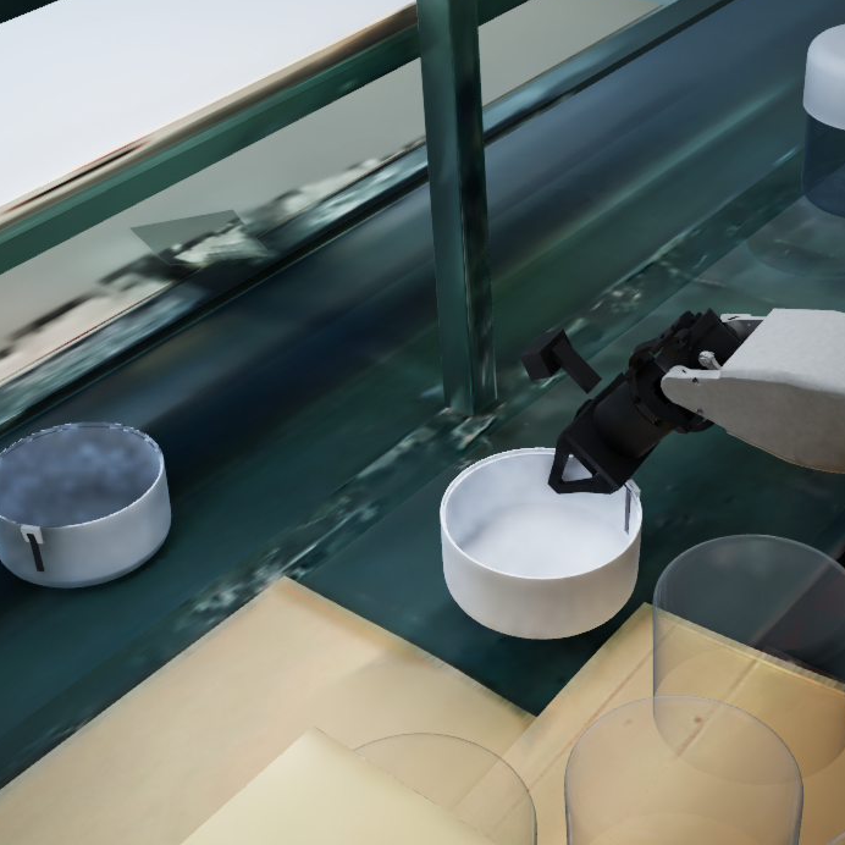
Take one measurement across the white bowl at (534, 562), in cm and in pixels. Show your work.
Physical span ~ 16.4 cm
Edges: (442, 543), (639, 543)
Span in the image = 639 - 442 = 197 px
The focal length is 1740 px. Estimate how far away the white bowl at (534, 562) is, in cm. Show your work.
Distance = focal length * physical span / span in the image = 1740 * 16.4 / 197 = 144.9 cm
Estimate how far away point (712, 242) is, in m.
2.094
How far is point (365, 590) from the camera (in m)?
1.581
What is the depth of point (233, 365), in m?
1.926
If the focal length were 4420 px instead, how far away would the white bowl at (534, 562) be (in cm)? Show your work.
Distance = focal length * physical span / span in the image = 4420 * 16.4 / 197 = 368.0 cm
